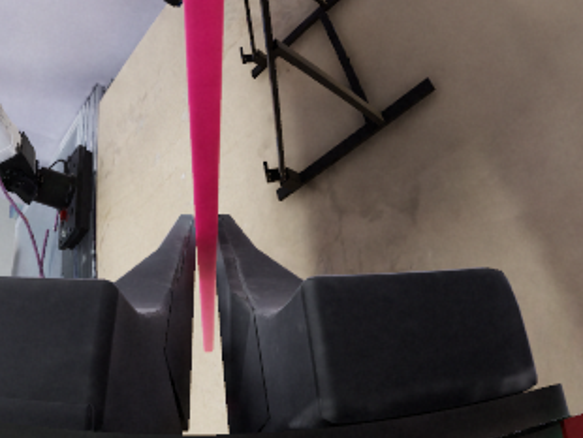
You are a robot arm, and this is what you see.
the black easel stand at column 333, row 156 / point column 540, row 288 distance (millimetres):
177
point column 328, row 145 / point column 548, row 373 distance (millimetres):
226
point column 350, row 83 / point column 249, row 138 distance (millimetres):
124
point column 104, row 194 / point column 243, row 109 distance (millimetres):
333
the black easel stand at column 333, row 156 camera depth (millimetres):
332
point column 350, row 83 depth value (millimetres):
339
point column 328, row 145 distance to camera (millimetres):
346
